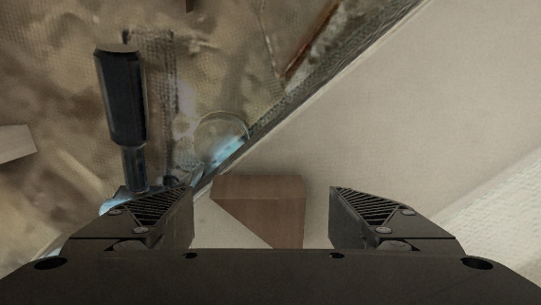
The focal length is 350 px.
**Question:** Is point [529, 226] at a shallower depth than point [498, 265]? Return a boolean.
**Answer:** False

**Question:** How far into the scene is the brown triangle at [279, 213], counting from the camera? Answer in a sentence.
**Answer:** Relative to the camera, the brown triangle at [279, 213] sits at a depth of 187 mm.

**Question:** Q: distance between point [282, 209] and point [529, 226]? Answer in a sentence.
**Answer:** The real-world distance between point [282, 209] and point [529, 226] is approximately 125 mm.

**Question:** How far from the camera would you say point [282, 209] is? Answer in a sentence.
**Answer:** The camera is separated from point [282, 209] by 186 mm.

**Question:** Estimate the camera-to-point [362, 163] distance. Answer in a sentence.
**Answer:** Seen from the camera, point [362, 163] lies at a depth of 203 mm.

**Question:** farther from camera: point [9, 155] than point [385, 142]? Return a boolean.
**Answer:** True

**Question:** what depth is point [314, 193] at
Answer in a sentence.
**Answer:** The distance from the camera to point [314, 193] is 211 mm.

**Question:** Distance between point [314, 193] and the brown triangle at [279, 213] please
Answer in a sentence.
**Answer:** The 3D distance between point [314, 193] and the brown triangle at [279, 213] comes to 33 mm.

